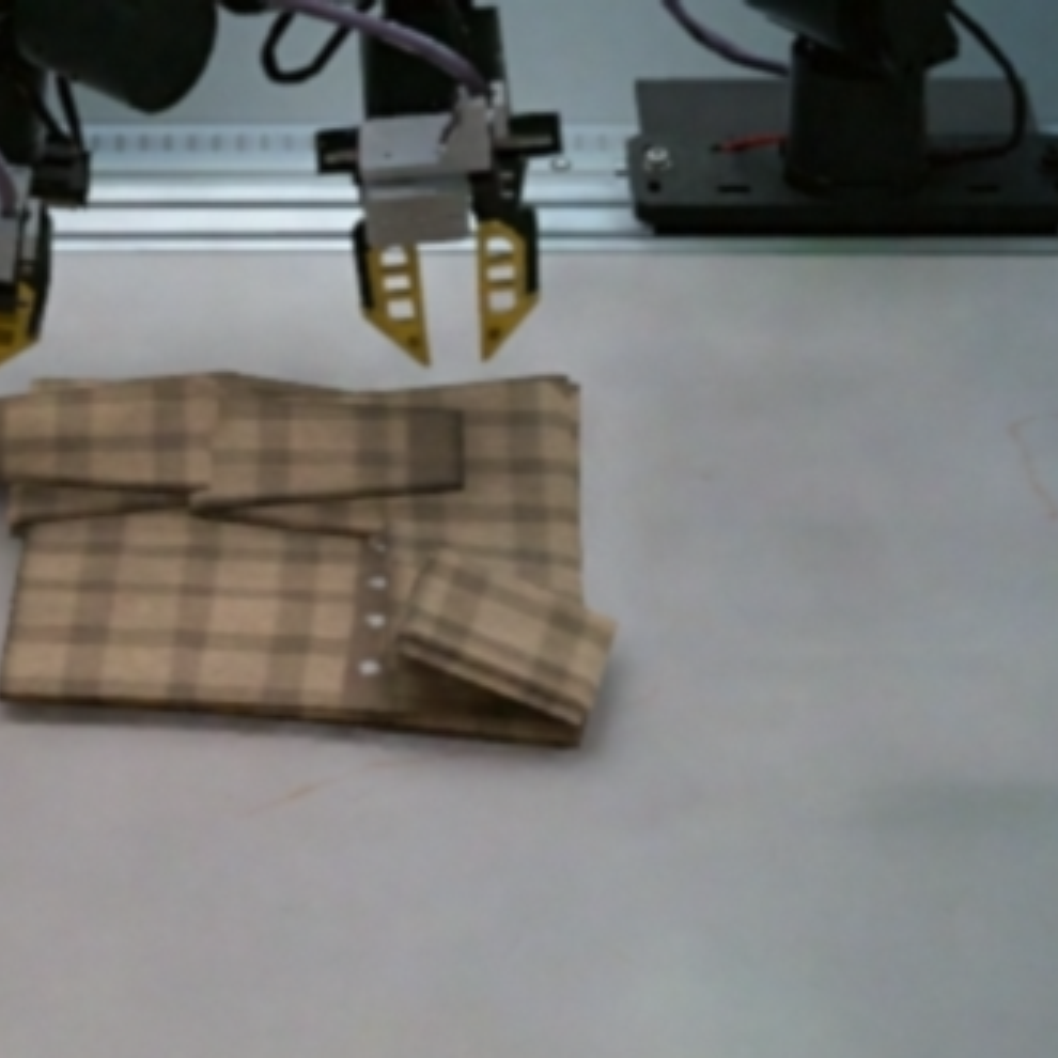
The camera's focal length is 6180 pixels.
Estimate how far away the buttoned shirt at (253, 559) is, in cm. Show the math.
Actual size: about 22.4 cm
Opposite edges: (23, 557), (583, 562)
Size in the image = sqrt((583 - 23)^2 + (562 - 557)^2) = 560 px
Distance = focal length * actual size / size in the image = 6180 * 22.4 / 560 = 247.2 cm
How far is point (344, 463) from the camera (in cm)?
253.4
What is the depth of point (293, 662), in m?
2.40
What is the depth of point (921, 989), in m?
2.23
